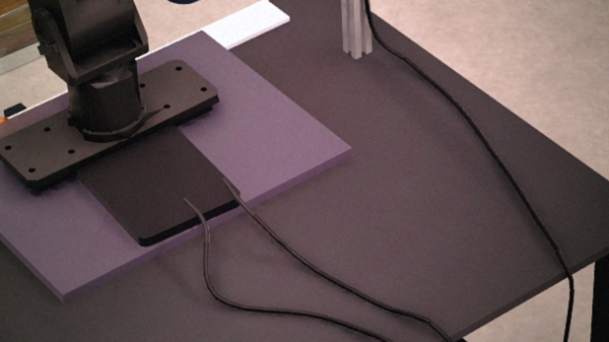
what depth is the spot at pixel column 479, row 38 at 10.4 ft
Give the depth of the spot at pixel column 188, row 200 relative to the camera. 5.9 ft
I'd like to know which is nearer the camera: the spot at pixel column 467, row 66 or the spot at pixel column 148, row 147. The spot at pixel column 148, row 147
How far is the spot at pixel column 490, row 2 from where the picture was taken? 10.6 ft
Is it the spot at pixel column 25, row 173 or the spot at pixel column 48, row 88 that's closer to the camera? The spot at pixel column 25, row 173
